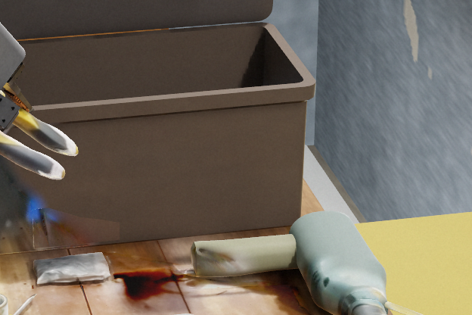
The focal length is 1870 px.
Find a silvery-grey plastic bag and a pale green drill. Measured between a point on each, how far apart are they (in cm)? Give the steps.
Silvery-grey plastic bag: at (89, 268), depth ≈ 218.3 cm
Pale green drill: at (330, 282), depth ≈ 207.6 cm
Difference in the image plane ≈ 27.7 cm
Depth difference = 218.3 - 207.6 = 10.7 cm
Straight-line distance = sqrt(difference in the image plane^2 + depth difference^2) = sqrt(27.7^2 + 10.7^2) = 29.7 cm
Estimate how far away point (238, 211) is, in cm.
227.7
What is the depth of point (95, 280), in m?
2.173
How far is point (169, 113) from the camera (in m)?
2.189
